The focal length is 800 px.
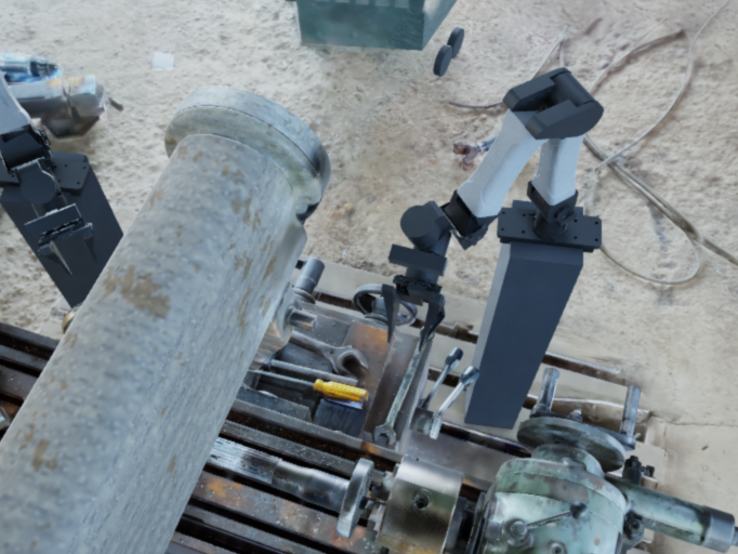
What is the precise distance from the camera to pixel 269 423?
127.7cm

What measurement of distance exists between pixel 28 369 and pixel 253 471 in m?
0.50

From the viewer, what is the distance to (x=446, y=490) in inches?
39.90

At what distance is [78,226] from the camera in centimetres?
144.6

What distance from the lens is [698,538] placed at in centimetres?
105.2

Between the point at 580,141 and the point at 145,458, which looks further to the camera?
the point at 580,141

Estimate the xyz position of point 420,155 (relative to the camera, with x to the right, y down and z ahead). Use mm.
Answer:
(186, -442, 2896)

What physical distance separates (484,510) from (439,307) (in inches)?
12.85

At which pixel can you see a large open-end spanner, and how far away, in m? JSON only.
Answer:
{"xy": [338, 357], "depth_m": 1.535}

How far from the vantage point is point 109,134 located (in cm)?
295.2

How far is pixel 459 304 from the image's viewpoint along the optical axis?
2.52 meters

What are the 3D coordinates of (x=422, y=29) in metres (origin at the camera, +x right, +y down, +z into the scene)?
(0.181, -0.837, 2.706)

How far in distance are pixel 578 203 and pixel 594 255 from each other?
216mm

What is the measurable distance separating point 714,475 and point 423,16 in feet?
5.53

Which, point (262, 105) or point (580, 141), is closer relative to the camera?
point (262, 105)

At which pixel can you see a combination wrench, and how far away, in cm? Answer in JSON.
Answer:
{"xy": [376, 434], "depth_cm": 150.8}

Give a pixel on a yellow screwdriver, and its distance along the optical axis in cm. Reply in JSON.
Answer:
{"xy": [359, 399], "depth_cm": 147.7}

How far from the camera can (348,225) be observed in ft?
8.99

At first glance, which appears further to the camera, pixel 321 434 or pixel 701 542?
pixel 321 434

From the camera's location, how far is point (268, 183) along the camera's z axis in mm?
896
